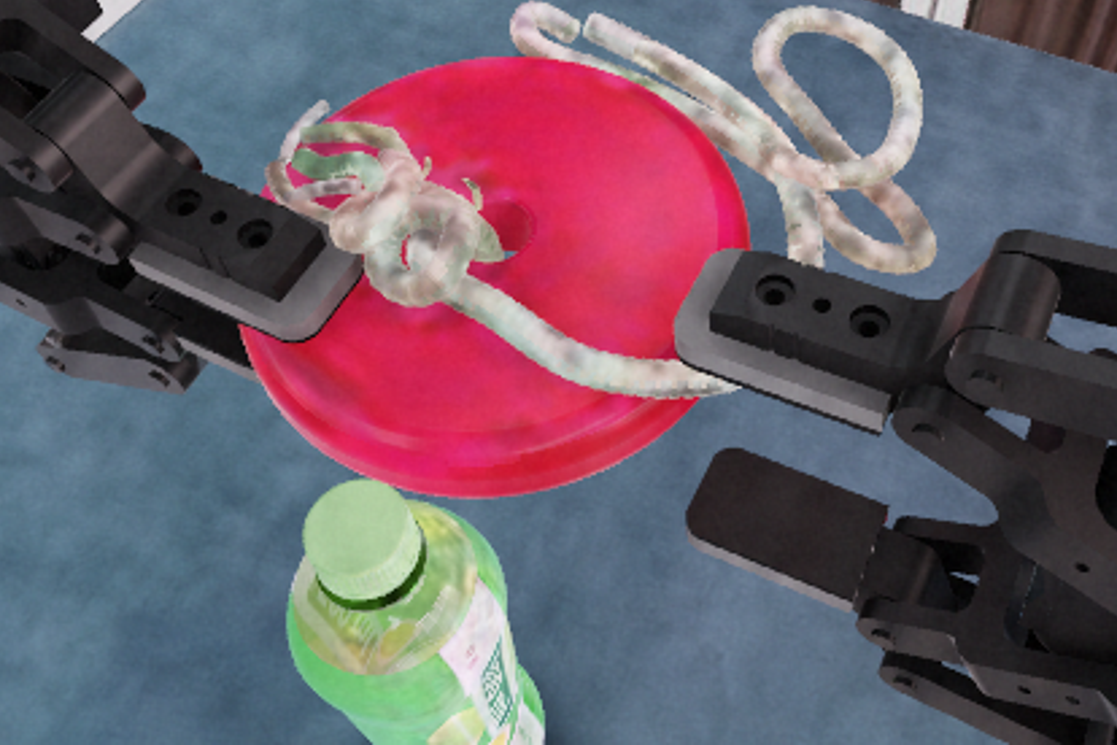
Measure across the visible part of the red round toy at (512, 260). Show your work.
Physical size ≈ 15.1 cm
Edges: (261, 380), (914, 70)
Size in pixels = √((914 - 261)² + (380 - 70)²) = 723 px
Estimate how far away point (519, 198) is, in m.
0.249
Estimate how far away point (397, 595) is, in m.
0.364
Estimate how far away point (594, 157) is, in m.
0.254
